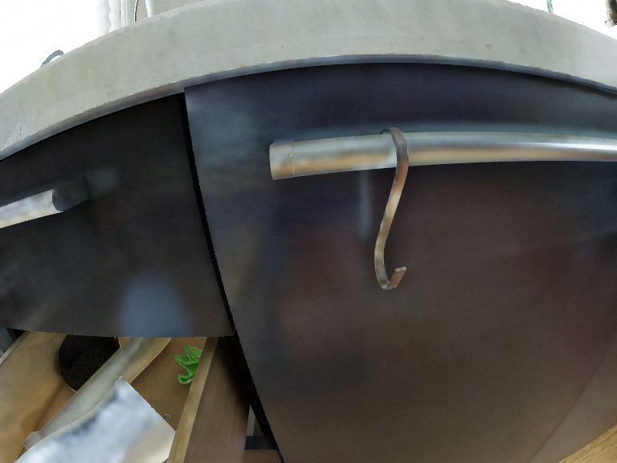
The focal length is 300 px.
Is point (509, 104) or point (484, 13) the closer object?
point (484, 13)

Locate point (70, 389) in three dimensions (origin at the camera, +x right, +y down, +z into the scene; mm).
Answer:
(-294, 195, 258)

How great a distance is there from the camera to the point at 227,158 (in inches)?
5.67

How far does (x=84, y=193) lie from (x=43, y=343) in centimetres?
26.7

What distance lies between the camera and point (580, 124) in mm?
137

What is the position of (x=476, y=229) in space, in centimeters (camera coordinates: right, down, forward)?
(10.0, -0.1, 16.2)

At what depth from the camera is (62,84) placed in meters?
0.110

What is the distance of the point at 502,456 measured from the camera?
30.6 centimetres

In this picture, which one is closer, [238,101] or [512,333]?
[238,101]

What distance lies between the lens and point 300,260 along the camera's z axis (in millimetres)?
166

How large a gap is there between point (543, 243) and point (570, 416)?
1.362 feet

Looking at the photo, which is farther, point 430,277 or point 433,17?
point 430,277

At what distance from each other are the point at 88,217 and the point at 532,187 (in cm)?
28.0

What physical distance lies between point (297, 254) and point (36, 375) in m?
0.354

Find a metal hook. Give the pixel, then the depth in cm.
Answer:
(378, 265), 14.8 cm

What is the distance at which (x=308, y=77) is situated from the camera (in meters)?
0.131

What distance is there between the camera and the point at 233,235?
15.9 cm

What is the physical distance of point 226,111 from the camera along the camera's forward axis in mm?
135
